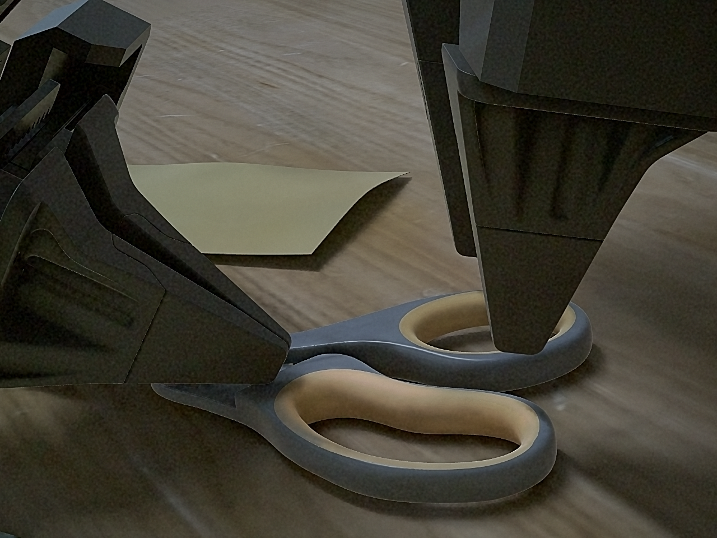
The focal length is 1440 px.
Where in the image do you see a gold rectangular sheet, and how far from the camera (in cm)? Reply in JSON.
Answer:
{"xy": [279, 208], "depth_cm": 48.5}

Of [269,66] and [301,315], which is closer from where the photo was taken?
[301,315]

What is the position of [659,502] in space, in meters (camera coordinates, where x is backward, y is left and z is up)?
(-0.311, -0.065, -0.051)

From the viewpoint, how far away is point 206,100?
0.634 m

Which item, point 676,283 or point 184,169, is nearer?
point 676,283

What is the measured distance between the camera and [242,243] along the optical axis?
1.524 feet

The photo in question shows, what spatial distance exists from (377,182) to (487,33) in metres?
0.247

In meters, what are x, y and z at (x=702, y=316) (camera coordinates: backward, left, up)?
(-0.386, -0.092, -0.013)

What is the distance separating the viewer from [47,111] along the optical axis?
390 millimetres

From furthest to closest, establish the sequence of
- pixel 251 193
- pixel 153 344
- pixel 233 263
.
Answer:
pixel 251 193
pixel 233 263
pixel 153 344

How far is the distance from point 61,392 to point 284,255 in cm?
9.6

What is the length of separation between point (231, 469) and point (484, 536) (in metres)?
0.070

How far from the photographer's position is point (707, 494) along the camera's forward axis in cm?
31.2

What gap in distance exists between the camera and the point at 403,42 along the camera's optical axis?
0.677 m

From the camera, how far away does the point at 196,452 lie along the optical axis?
14.05 inches

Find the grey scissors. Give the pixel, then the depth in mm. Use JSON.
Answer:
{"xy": [347, 355], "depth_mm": 375}

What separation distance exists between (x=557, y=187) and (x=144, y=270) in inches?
3.88

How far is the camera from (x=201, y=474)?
34.7 cm

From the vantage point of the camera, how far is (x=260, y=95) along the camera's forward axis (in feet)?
2.064
